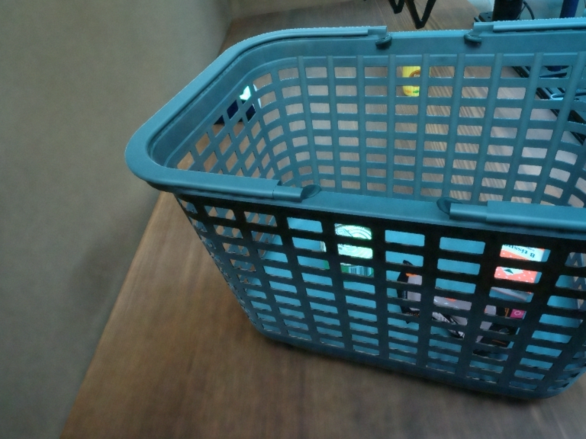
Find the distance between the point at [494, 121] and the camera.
Around 0.473 meters.

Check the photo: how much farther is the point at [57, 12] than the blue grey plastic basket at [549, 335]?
About 0.096 meters.

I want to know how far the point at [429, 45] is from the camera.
The camera is 0.449 meters from the point at [429, 45].

